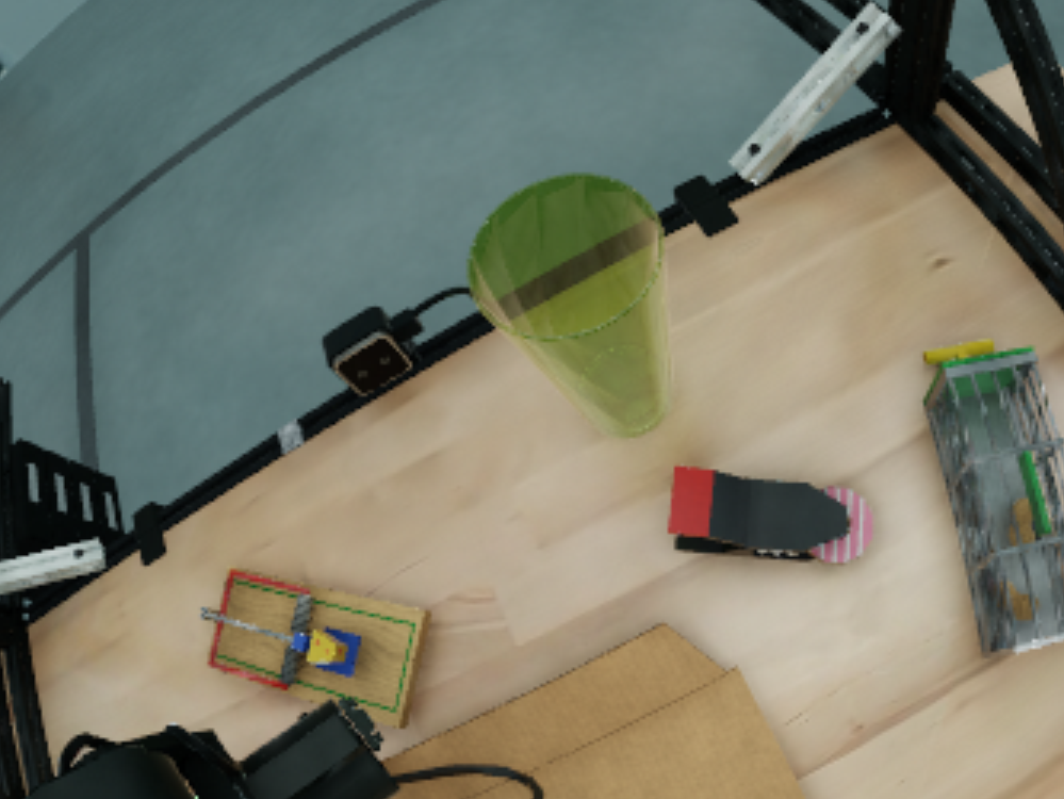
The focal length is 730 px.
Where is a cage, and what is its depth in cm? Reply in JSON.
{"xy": [976, 439], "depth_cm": 36.4}
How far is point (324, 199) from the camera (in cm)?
175.9
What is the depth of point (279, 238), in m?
1.770
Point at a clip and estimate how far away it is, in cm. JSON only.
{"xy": [771, 516], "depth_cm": 37.3}
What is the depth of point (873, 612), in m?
0.363
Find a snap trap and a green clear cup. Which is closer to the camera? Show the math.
Snap trap: pixel (263, 612), depth ≈ 46.9 cm
Green clear cup: pixel (576, 314), depth ≈ 40.6 cm
Compare the depths: 40.6 < 46.9
Answer: green clear cup
